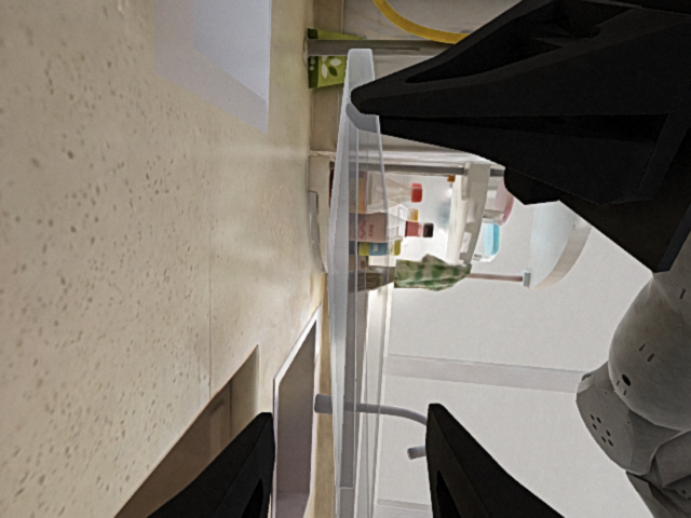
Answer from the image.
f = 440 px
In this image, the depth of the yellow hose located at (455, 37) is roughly 69.5 centimeters.
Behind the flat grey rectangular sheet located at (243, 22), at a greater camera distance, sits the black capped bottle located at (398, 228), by 48.5 centimeters.
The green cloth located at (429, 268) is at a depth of 93.5 centimeters.
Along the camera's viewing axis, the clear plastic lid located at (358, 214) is 7.5 centimeters out.
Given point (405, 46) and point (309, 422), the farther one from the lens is point (309, 422).
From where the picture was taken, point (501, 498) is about 6.6 centimeters away.
